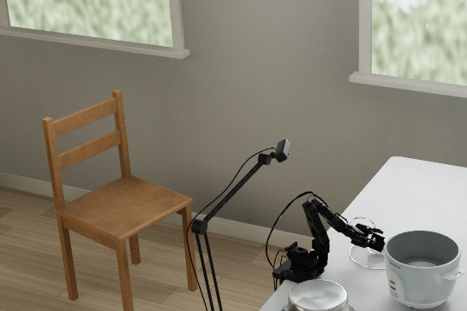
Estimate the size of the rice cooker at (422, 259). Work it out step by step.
Real size ≈ 24.1 cm
Edge pixels: (419, 229), (429, 308)
Size in pixels = √((429 − 419)² + (308 − 229)²) = 80 px
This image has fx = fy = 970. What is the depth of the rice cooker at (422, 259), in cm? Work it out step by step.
Depth = focal length × real size ÷ size in pixels = 970 × 24.1 ÷ 80 = 292.2 cm
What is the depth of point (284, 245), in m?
4.557
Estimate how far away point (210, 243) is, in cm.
463.5
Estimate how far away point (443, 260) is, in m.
2.863
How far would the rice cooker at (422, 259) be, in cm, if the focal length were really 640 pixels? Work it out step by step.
Depth = focal length × real size ÷ size in pixels = 640 × 24.1 ÷ 80 = 192.8 cm
